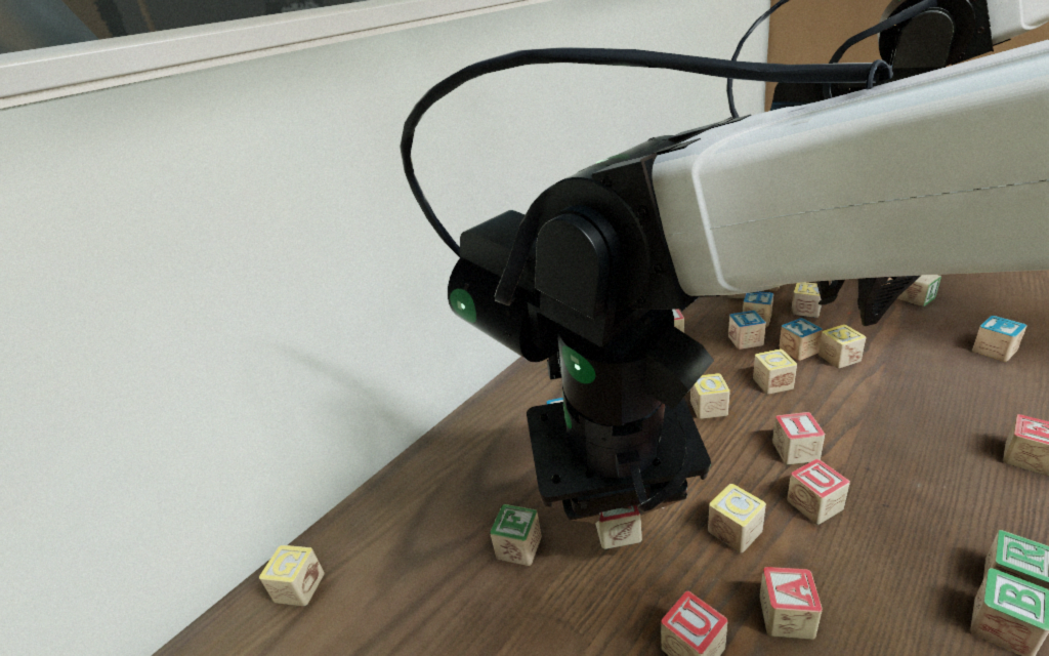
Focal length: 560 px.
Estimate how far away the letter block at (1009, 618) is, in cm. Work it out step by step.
Actual span ~ 4.3 cm
Edge pixels: (999, 646), (1025, 580)
Apparent span = sqrt((1025 - 999)**2 + (646 - 580)**2) = 71 px
Distance = focal length * actual span / apparent span = 560 * 4.3 / 71 = 33.9 cm
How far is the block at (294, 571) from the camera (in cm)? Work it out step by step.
Actual span ~ 4.8 cm
Edge pixels: (275, 602), (310, 547)
Apparent span = sqrt((310 - 275)**2 + (602 - 547)**2) = 65 px
Distance = focal length * actual span / apparent span = 560 * 4.8 / 65 = 41.4 cm
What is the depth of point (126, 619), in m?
0.389
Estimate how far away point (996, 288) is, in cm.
66.7
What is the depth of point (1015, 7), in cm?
38.0
